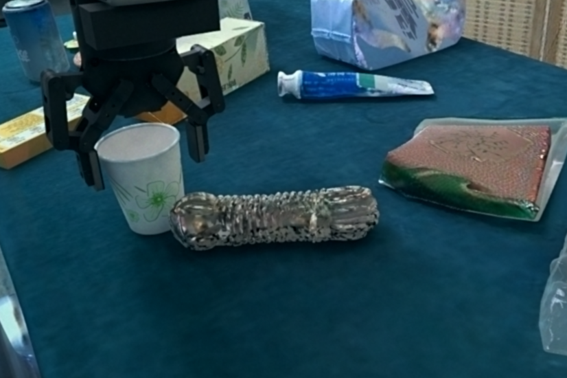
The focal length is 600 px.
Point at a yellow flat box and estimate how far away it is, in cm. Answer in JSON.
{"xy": [28, 140], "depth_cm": 68.1}
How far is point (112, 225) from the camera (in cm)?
55.9
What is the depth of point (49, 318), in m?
0.455
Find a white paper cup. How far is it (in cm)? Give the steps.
Location: (158, 185)
Opposite edges: (114, 192), (181, 163)
Span in pixels = sqrt((181 - 114)^2 + (192 - 163)^2) = 73 px
Real span ≈ 6.2 cm
Distance from the camera = focal length * real span / span in pixels = 600 * 6.2 / 73 = 51.0 cm
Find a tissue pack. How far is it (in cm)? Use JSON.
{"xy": [353, 33], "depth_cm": 81.5}
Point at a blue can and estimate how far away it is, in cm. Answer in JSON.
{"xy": [42, 36], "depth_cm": 86.9}
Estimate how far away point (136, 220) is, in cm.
53.2
